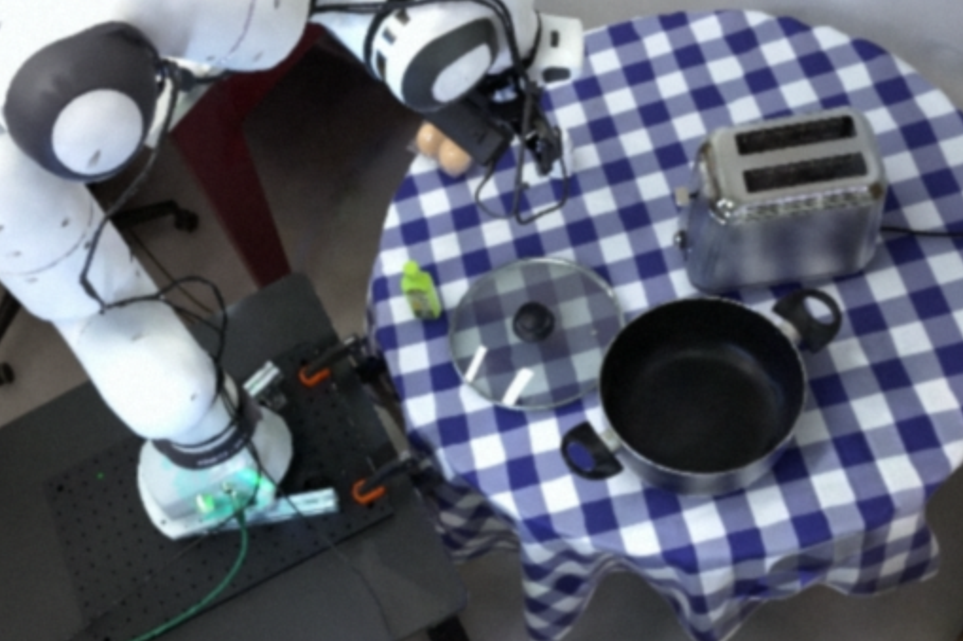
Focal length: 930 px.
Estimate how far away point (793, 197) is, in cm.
111.7
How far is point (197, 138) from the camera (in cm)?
174.3
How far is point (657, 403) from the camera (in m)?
1.248
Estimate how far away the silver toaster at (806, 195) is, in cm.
113.8
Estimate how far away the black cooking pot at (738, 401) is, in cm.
116.0
